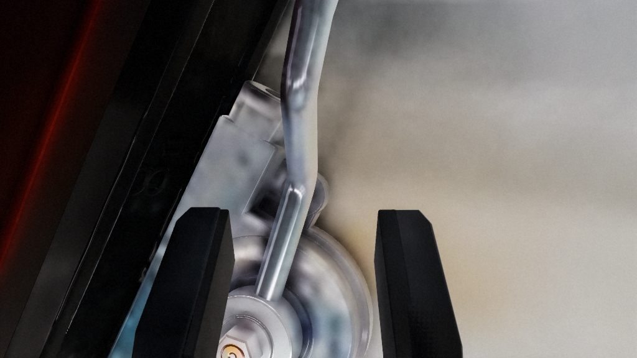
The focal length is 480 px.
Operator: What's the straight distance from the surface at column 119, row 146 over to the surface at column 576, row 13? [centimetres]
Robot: 15.9 cm
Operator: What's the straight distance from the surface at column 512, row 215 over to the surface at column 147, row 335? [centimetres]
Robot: 13.6 cm
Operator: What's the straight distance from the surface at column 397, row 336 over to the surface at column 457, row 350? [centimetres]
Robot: 1.0 cm
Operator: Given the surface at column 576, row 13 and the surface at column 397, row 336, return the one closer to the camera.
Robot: the surface at column 397, row 336
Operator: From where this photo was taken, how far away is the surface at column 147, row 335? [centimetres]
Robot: 7.8 cm
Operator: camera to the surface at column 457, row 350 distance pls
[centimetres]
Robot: 7.7 cm
